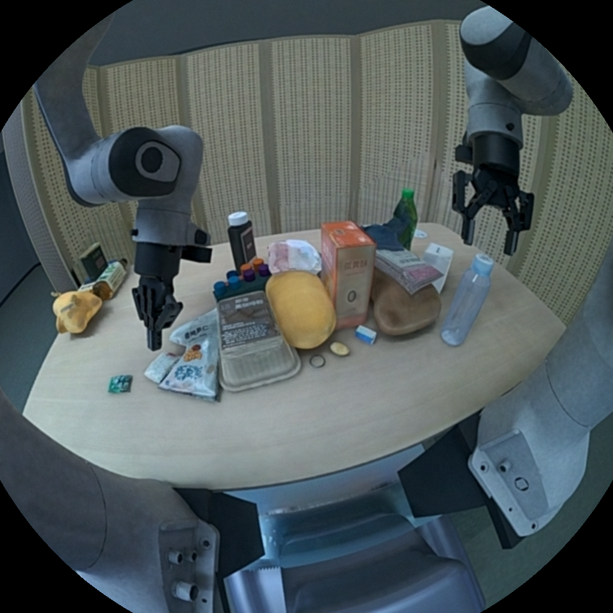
The distance from the small white packet at [153, 370] to the orange box at [351, 246] is 0.38 m.
The camera sees the small white packet at [153, 370] at a depth of 0.35 m.
In the depth comparison of the surface at [215, 149] and the clear plastic box at [264, 358], the closer one is the clear plastic box at [264, 358].
